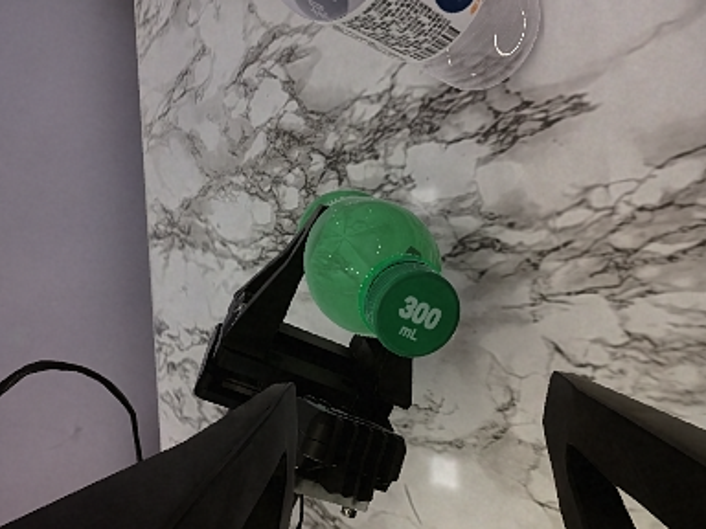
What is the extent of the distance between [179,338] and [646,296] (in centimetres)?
50.3

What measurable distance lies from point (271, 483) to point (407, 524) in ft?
1.033

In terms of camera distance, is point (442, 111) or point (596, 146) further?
point (442, 111)

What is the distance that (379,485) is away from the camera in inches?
6.37

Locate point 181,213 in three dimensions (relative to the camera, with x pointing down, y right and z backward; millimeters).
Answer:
(-60, -205, -558)

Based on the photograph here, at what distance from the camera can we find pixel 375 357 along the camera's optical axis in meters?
0.244

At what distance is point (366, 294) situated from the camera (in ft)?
0.524

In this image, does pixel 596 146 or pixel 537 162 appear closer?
pixel 596 146

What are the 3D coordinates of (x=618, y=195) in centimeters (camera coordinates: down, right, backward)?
(-3.6, 14.0, -24.4)

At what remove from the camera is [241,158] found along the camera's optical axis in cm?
47.0

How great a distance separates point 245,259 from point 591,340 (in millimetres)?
328

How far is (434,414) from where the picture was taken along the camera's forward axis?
32.8cm

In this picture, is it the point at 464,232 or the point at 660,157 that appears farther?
the point at 464,232

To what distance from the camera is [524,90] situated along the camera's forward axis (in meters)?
0.275

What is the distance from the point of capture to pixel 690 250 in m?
0.224

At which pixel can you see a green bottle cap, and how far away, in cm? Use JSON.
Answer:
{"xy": [431, 315], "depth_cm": 15.0}

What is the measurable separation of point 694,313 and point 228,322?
0.225 meters

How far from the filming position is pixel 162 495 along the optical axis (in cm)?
4.5
